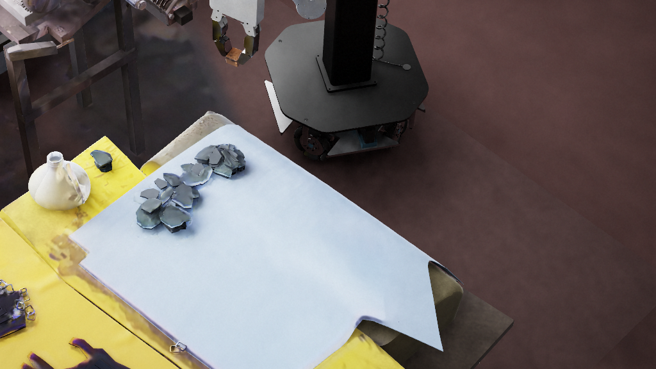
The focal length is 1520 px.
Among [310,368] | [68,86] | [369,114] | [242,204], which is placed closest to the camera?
[310,368]

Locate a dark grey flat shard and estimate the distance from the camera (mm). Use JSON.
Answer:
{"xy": [182, 193], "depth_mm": 4099}

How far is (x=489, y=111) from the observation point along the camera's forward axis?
549.2 centimetres

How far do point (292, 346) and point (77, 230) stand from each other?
2.212 ft

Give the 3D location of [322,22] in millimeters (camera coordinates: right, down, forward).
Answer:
(-19, -574, 5383)

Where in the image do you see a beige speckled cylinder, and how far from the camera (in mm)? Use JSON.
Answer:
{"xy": [213, 121], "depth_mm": 4320}

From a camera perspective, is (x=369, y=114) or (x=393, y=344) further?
(x=369, y=114)

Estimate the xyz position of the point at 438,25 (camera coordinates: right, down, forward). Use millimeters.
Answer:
(420, -605, 5763)

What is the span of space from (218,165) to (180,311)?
475mm

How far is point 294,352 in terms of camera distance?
381.1 centimetres

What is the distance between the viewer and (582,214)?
204.83 inches

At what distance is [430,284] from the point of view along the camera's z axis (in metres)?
3.983

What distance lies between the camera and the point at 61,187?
4030mm

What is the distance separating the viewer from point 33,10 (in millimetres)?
4485

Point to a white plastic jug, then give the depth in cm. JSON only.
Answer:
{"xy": [52, 176], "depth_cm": 402.4}

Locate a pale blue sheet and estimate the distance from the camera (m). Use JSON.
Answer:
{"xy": [250, 264], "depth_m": 3.976}

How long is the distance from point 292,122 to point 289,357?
1584mm

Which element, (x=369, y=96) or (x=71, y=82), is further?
(x=369, y=96)

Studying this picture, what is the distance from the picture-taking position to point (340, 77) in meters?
5.146

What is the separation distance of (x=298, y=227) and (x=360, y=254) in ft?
0.601

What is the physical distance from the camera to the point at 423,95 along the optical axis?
5.180 meters
